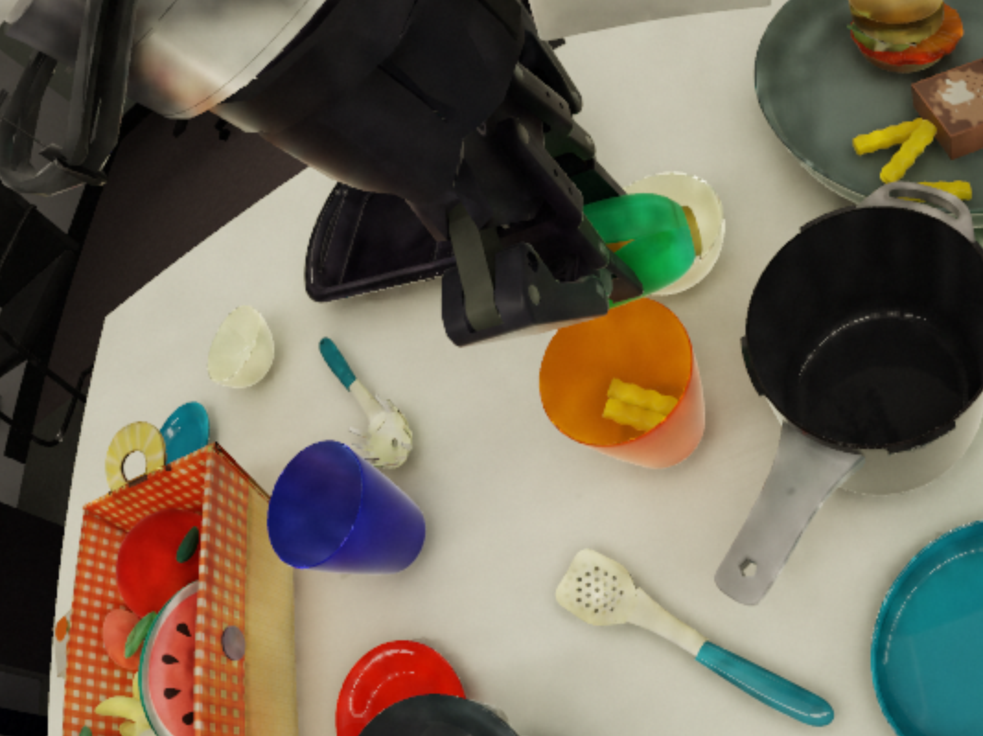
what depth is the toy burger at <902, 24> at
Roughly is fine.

From the viewpoint of this photo, the toy burger at <902, 24> is 34 centimeters away.

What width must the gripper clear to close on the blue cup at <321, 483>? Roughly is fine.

The span of the blue cup at <321, 483> from edge to edge is 9 centimeters.

